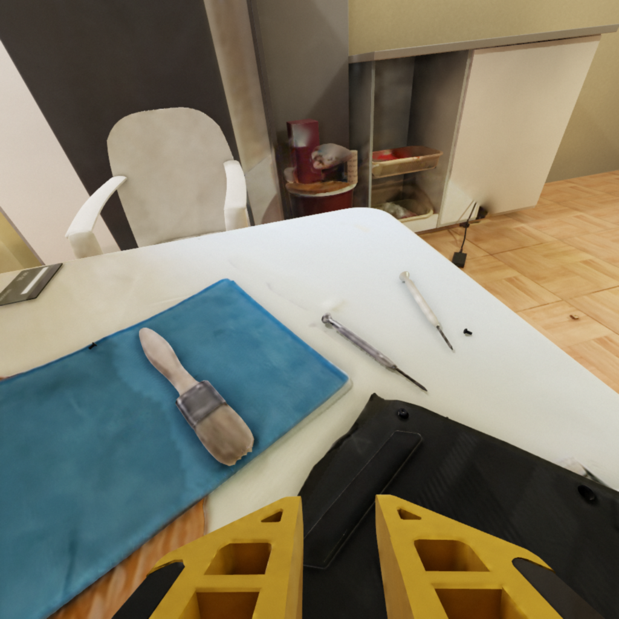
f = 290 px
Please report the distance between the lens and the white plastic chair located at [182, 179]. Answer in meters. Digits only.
1.009
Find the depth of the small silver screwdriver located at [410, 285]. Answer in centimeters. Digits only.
28.4
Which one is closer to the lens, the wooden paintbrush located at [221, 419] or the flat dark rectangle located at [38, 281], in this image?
wooden paintbrush
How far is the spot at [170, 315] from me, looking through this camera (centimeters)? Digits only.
28.4
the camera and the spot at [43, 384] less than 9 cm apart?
No.
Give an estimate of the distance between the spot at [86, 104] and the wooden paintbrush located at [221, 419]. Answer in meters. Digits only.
1.253
